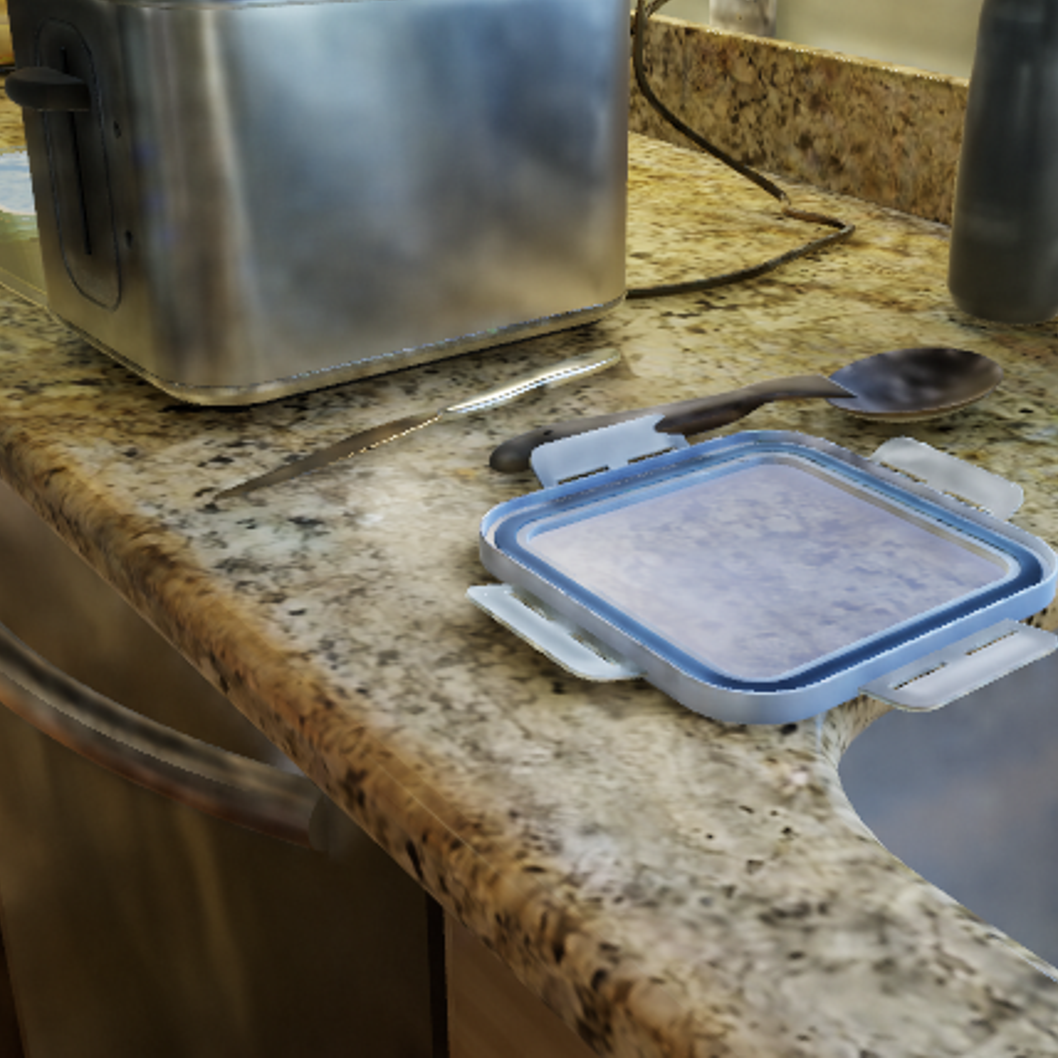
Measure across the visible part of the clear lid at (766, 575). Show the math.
Real size ≈ 21.0 cm
Opposite edges: (479, 550), (1050, 601)
Size in the image = √((1050 − 479)² + (601 − 550)²) = 573 px
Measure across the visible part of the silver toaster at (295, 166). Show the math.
Real size ≈ 28.3 cm
Opposite edges: (29, 174), (627, 158)
Size in the image = √((627 − 29)² + (174 − 158)²) = 598 px
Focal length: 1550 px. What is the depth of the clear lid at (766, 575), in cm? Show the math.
Depth = focal length × real size ÷ size in the image = 1550 × 21.0 ÷ 573 = 56.8 cm
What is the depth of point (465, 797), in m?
0.45
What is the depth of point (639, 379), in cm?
77.4
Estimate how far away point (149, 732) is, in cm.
63.6
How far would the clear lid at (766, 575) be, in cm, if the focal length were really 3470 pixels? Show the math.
Depth = focal length × real size ÷ size in the image = 3470 × 21.0 ÷ 573 = 127.2 cm
